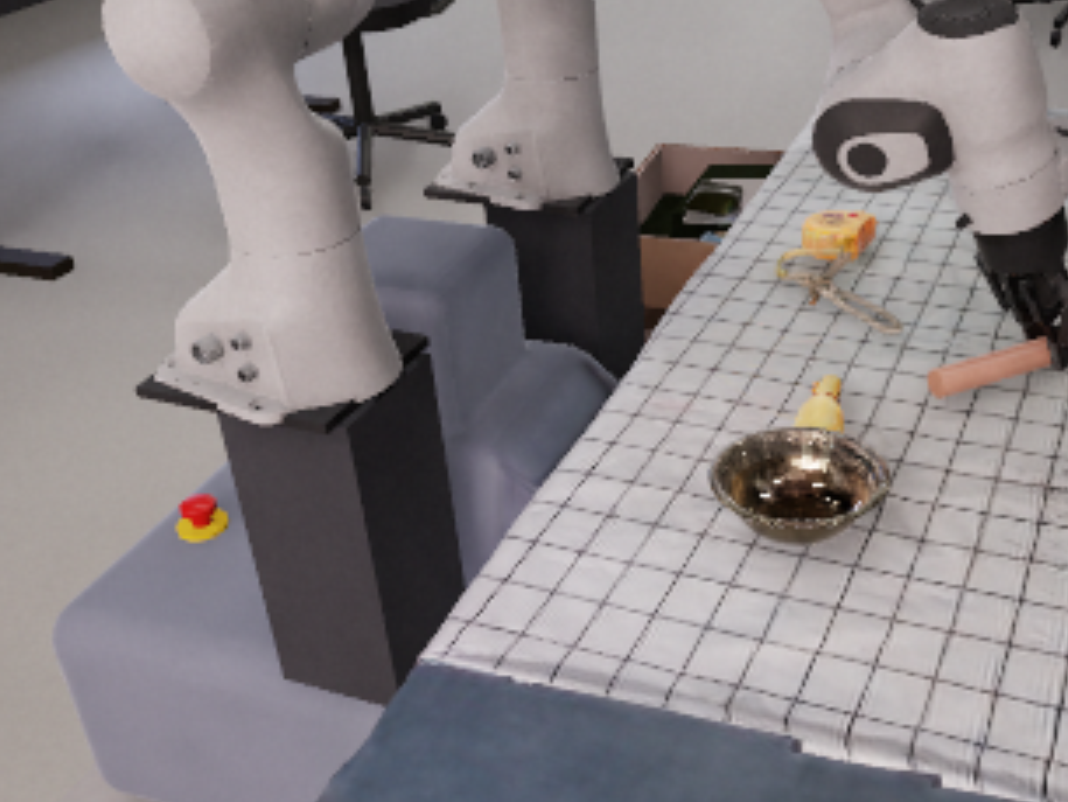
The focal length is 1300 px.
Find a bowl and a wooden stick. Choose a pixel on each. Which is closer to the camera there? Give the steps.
Bowl: at (817, 488), depth ≈ 99.6 cm
Wooden stick: at (975, 365), depth ≈ 111.1 cm
Depths: 99.6 < 111.1
Answer: bowl
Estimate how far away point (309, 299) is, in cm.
108.7
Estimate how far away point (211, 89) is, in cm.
94.2
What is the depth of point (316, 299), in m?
1.089
